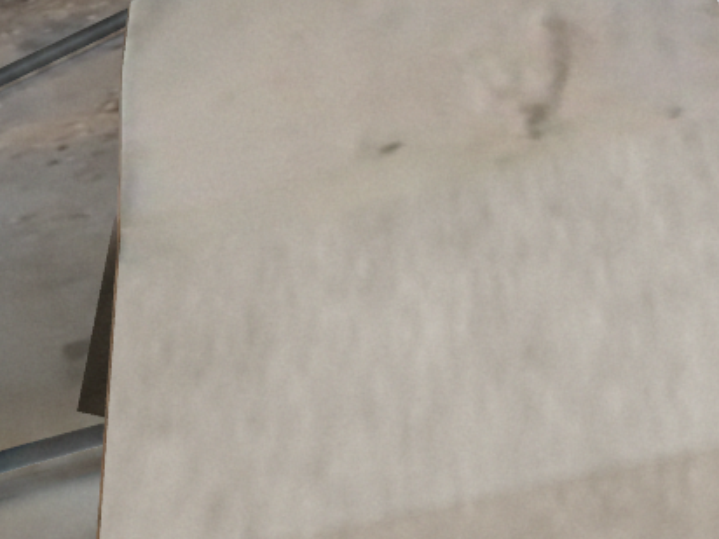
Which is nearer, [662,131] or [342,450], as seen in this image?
[342,450]

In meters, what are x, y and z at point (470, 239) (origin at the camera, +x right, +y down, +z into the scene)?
(0.036, -0.010, 0.909)

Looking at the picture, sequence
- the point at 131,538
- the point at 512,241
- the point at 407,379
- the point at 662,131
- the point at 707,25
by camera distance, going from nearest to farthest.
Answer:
the point at 131,538 → the point at 407,379 → the point at 512,241 → the point at 662,131 → the point at 707,25

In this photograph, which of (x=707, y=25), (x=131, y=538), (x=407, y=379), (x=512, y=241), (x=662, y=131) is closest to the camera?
(x=131, y=538)

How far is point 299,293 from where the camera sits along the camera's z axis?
888 millimetres

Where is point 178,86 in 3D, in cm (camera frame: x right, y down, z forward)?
(-6.6, -6.7, 102.8)

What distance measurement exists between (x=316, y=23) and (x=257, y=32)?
0.075 feet

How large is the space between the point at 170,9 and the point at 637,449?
1.197ft

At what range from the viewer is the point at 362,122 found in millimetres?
989

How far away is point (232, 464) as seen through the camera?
31.73 inches

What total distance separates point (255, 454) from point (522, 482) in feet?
0.261

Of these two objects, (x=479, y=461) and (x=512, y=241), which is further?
(x=512, y=241)

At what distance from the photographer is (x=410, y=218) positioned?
36.41 inches

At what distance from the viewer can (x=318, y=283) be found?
0.893m

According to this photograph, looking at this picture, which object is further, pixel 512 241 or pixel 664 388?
pixel 512 241

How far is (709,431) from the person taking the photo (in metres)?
0.800

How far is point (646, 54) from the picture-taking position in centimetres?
101.7

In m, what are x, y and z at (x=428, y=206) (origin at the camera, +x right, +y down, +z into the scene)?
(0.023, -0.021, 0.931)

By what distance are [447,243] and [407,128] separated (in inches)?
3.38

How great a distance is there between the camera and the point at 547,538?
2.576 ft

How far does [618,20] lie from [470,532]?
12.55 inches

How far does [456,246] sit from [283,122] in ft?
0.378

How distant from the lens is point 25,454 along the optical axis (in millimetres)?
1125
